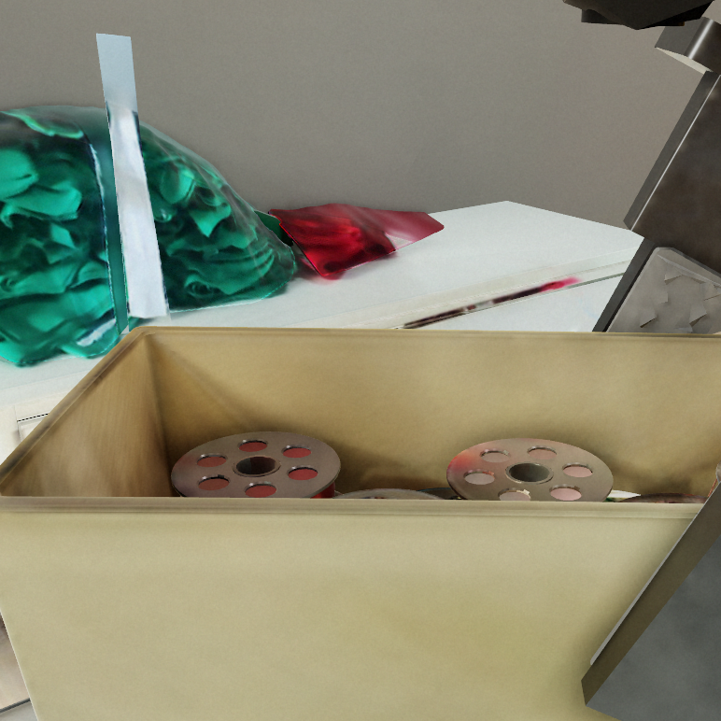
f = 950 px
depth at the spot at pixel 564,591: 0.106 m
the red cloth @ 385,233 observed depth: 1.702 m
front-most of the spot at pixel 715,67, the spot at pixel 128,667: the spot at pixel 128,667
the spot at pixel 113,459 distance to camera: 0.146 m
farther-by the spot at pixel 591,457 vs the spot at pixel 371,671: 0.037 m
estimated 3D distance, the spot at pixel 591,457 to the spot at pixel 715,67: 0.063 m
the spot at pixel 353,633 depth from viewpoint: 0.111 m
